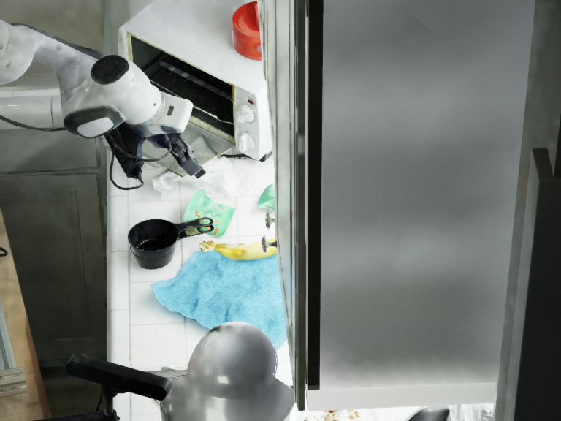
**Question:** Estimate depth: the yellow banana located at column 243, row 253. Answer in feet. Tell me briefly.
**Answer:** Somewhere near 13.6ft.

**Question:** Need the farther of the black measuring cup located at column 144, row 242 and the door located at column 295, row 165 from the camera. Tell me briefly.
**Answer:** The black measuring cup.

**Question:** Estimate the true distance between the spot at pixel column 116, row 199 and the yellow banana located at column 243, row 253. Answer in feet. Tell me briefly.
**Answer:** approx 1.1ft

